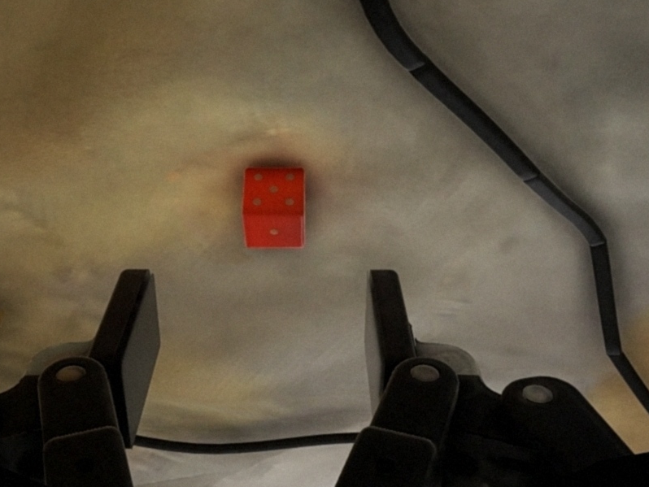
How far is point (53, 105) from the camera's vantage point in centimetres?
18.8

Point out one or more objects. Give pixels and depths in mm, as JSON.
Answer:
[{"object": "black cord", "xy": [430, 71], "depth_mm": 169}]

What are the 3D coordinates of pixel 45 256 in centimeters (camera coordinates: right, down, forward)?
(-8.5, 0.4, 25.1)

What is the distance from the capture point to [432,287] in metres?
0.258

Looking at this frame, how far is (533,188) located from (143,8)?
10.3 cm

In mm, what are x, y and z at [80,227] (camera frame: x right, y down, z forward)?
(-71, -5, 240)

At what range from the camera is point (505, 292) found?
10.37 inches

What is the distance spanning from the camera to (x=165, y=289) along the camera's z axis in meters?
0.261

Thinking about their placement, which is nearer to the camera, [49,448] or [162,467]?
[49,448]

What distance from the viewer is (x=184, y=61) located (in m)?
0.177

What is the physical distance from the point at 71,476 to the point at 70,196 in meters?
0.122

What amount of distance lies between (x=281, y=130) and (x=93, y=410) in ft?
0.302

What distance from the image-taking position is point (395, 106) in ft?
0.638

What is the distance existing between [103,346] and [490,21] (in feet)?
0.334

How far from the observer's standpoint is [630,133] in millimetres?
205

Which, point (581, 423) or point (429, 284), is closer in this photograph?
point (581, 423)

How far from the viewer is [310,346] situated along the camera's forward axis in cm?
27.9

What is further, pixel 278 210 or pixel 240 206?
pixel 240 206
